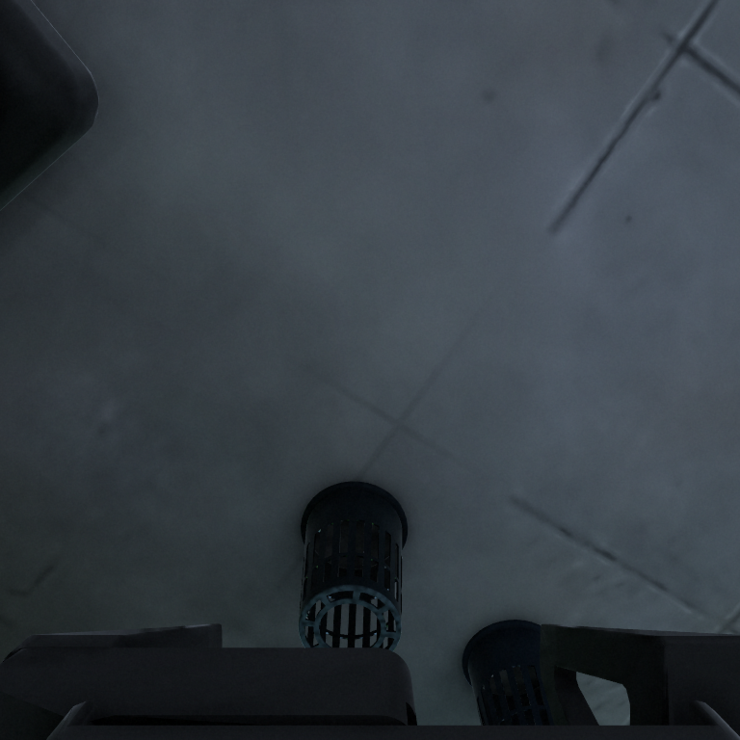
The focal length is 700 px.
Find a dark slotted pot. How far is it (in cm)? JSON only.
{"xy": [354, 587], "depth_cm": 41.0}
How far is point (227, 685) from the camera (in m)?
0.11
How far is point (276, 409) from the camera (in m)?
0.49
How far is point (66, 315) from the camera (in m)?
0.47
